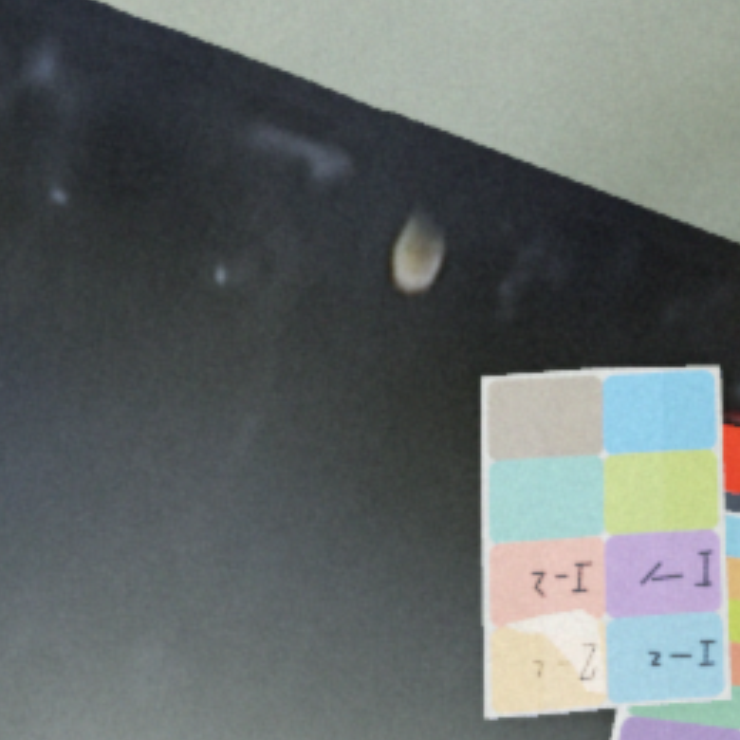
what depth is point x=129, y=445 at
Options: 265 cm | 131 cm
265 cm
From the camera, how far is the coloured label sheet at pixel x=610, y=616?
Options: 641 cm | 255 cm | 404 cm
255 cm
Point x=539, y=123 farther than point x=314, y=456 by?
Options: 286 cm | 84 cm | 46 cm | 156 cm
84 cm
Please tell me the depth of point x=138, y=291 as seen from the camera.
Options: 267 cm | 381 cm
267 cm
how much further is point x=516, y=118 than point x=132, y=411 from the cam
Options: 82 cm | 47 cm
82 cm
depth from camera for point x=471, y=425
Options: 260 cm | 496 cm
260 cm
